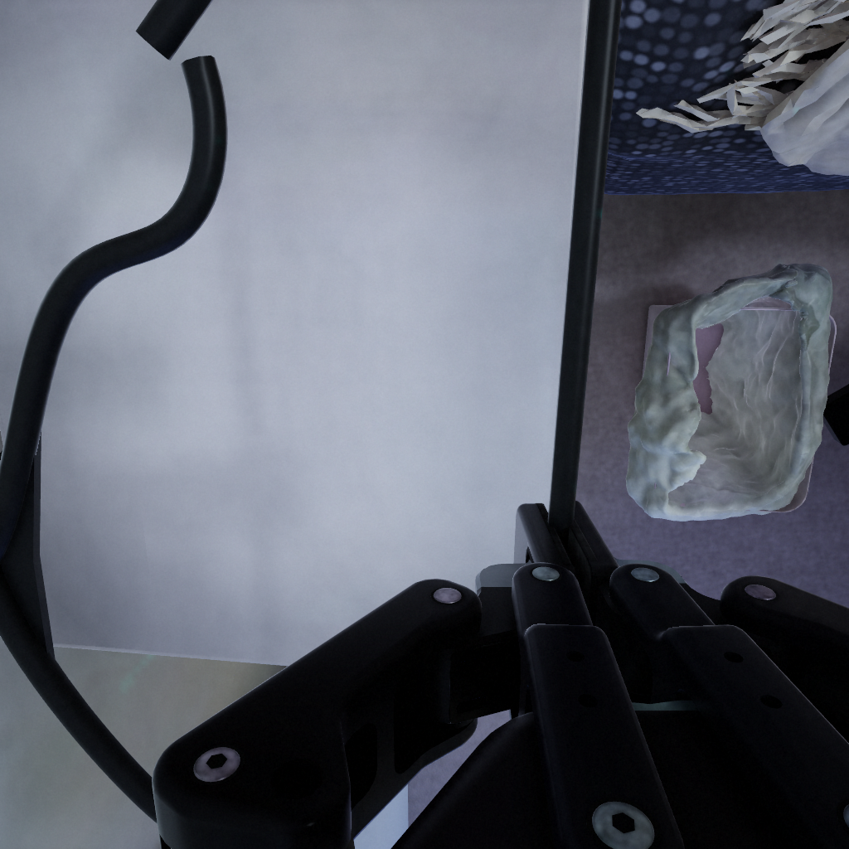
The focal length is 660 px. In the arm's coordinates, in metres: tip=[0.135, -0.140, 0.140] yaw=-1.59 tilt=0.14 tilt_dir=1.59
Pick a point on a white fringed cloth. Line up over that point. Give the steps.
White fringed cloth: at (815, 123)
Where the gripper would land: (530, 384)
Error right in the image ~ 0.161 m
Error up in the image ~ 0.135 m
Image right, in the arm's axes = (cos(yaw), sin(yaw)) = (cos(-1.59), sin(-1.59)) = (-0.019, -1.000)
Image up, in the arm's axes = (-sin(yaw), cos(yaw)) = (1.000, -0.019)
Move = error right * image right + error up * image up = 0.161 * (-0.019, -1.000) + 0.135 * (1.000, -0.019) = (0.132, -0.164) m
Target = tip + move = (0.135, -0.140) + (0.132, -0.164) = (0.267, -0.304) m
Length of the move = sqrt(0.132**2 + (-0.164)**2) = 0.211 m
Lined up before the move (within 0.02 m)? 0.211 >= 0.02, so no
